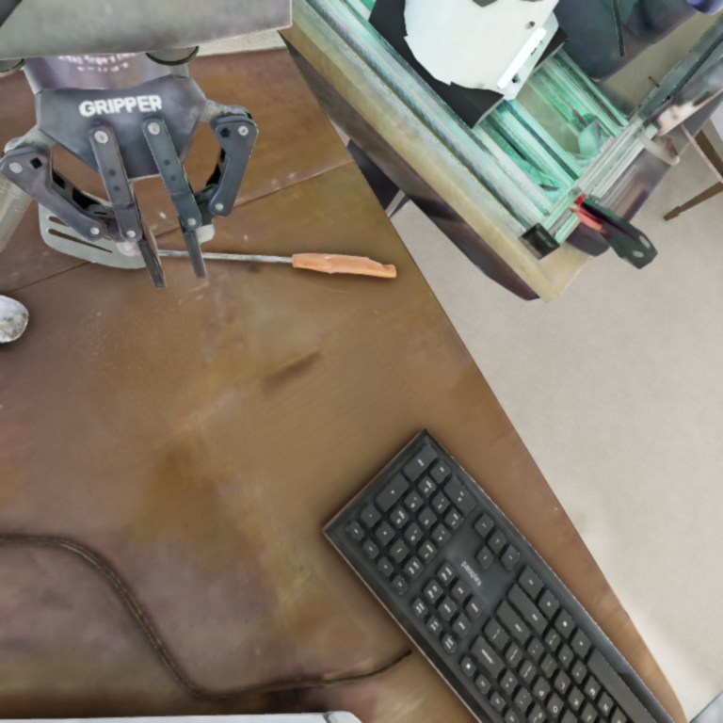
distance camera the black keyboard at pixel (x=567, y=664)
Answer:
approximately 457 millimeters
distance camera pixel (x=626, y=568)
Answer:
approximately 1405 millimeters
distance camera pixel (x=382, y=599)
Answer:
approximately 415 millimeters
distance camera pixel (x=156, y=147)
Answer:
approximately 272 millimeters
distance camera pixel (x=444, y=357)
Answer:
approximately 513 millimeters
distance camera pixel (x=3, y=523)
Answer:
approximately 366 millimeters
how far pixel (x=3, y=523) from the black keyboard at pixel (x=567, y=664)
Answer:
approximately 476 millimeters
